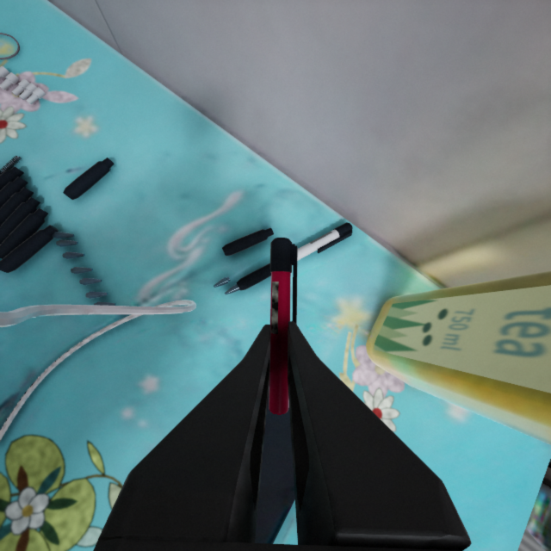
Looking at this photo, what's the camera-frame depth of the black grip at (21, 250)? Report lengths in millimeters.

187 mm or so.

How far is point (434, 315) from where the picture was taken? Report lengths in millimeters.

I'd estimate 144 mm.

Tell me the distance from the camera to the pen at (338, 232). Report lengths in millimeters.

About 218 mm from the camera.

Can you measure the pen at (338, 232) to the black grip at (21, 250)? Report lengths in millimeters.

About 277 mm.

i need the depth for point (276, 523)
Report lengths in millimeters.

169 mm, roughly.

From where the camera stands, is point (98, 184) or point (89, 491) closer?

The nearer one is point (89, 491).

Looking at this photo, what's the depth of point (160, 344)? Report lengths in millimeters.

Close to 194 mm.

